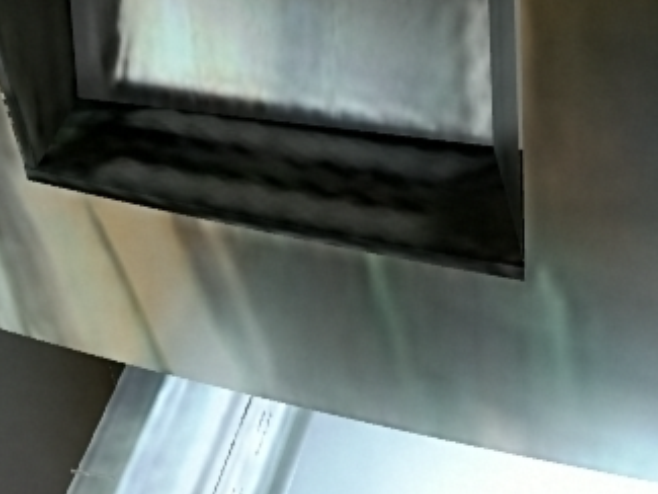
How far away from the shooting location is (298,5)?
0.71m

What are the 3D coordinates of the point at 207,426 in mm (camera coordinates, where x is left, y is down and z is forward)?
(69, 102, 903)

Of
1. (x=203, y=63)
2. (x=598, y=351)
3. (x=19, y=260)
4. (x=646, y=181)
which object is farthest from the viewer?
(x=19, y=260)

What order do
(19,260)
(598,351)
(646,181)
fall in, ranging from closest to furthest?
(646,181) → (598,351) → (19,260)

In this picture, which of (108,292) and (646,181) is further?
(108,292)

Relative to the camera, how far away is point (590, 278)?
2.138ft

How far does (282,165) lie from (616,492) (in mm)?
347

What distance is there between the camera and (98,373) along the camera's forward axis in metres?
1.03

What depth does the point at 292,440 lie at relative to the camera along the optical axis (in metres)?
0.99

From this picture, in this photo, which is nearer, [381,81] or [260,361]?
[381,81]

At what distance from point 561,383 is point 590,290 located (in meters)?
0.07

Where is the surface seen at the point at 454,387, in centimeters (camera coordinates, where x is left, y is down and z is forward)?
(-5.9, 6.6, 73.4)

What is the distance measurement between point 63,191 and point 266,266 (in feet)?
0.34

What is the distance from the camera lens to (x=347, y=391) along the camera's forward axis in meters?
0.77

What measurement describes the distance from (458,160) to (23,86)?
19.9 centimetres

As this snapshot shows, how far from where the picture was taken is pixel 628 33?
1.825 ft

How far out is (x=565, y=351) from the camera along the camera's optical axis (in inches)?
27.14

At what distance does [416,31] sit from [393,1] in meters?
0.02

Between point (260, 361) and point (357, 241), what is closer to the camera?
point (357, 241)

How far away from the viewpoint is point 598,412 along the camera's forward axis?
2.336 feet

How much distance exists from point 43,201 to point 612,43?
30.7cm

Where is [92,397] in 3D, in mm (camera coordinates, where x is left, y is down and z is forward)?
(157, 100, 1051)

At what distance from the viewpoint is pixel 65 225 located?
75.7 cm
